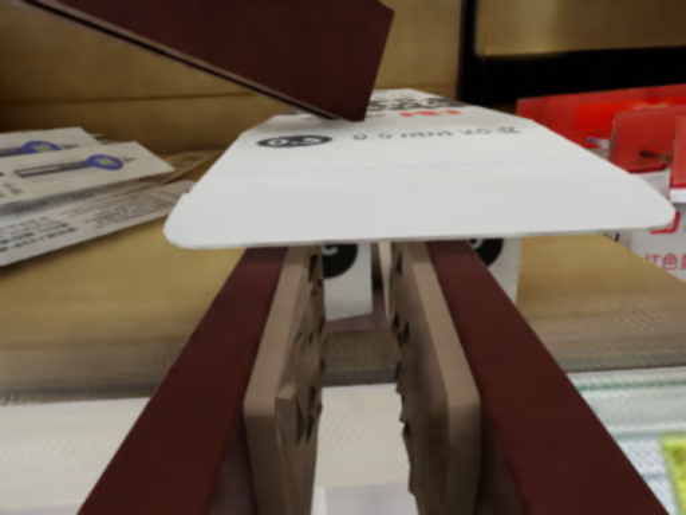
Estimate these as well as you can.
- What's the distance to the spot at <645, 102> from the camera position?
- 0.273 metres.
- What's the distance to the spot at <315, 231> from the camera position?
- 0.046 metres.
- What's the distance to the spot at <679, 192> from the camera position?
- 0.198 metres.
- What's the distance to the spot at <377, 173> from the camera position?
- 0.058 metres.
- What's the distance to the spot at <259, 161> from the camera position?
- 0.067 metres.
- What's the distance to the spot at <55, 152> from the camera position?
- 0.232 metres.
